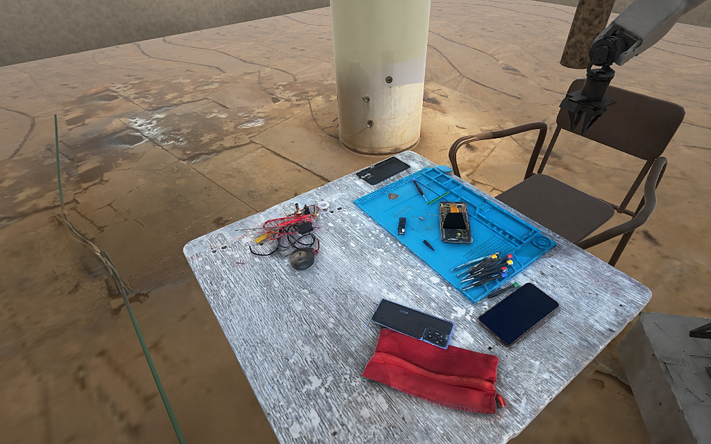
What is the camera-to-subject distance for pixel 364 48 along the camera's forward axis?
7.053 ft

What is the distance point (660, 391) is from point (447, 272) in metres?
0.84

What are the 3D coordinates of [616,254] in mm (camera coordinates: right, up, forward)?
(1085, -134, 1544)

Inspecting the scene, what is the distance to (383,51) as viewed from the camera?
2146 millimetres

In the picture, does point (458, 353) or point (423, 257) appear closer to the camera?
point (458, 353)

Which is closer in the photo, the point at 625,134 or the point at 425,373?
the point at 425,373

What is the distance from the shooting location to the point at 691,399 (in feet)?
3.45

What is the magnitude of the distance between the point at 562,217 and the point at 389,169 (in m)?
0.68

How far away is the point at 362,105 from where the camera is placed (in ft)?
7.81

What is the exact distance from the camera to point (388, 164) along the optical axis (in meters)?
1.25

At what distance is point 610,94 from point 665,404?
1010 mm

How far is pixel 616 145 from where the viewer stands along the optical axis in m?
1.34

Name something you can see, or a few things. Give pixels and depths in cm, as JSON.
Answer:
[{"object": "red zip pouch", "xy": [392, 367], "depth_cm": 68.3}, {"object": "open black phone", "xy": [449, 207], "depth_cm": 104.5}, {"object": "smartphone", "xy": [532, 308], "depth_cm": 78.3}, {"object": "blue silicone repair mat", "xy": [528, 239], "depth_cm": 93.4}, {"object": "blue edged black slab", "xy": [419, 324], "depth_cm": 76.9}, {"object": "black phone case", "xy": [398, 168], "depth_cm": 123.1}]

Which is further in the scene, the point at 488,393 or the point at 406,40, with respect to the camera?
the point at 406,40

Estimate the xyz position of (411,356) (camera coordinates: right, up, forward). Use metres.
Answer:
(0.107, -0.258, 0.710)

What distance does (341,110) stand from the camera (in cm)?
253.7

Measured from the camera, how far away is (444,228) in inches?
38.56

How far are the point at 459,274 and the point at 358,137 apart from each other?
1.84 metres
